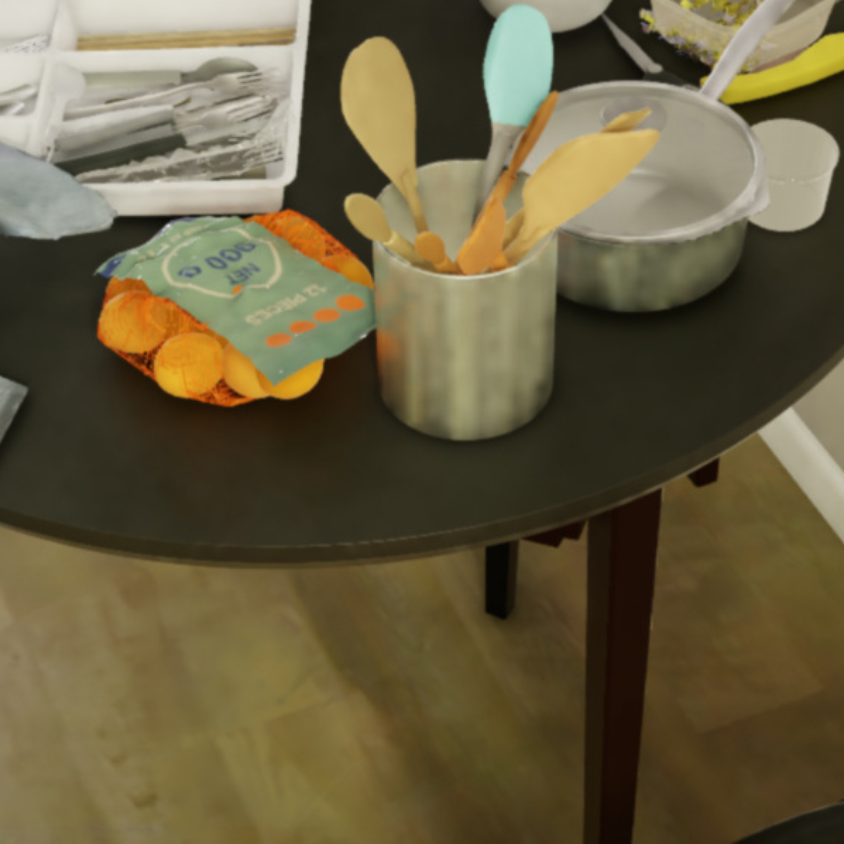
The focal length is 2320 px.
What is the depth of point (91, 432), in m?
1.731
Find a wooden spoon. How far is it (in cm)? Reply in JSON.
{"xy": [386, 83], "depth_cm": 165.9}
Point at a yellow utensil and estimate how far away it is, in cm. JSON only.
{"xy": [832, 52], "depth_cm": 200.4}
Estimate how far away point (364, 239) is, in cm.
188.0
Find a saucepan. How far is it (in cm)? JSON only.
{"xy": [676, 263], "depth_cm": 175.5}
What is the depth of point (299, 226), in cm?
177.4
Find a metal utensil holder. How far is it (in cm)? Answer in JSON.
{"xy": [455, 387], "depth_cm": 166.8}
